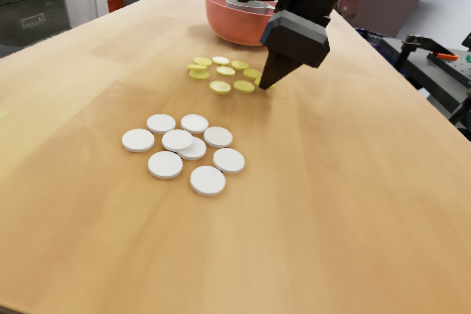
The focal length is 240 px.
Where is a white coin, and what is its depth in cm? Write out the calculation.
Position in the image: (185, 137)
Endpoints: (161, 141), (192, 141)
Size in the image = 192 - 161 = 31 px
Actual size ~ 2.8 cm
Depth = focal length * actual size / size in the image = 240 * 2.8 / 31 = 21.7 cm
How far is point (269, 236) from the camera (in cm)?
16.5
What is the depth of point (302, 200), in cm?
19.4
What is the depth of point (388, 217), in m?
0.192
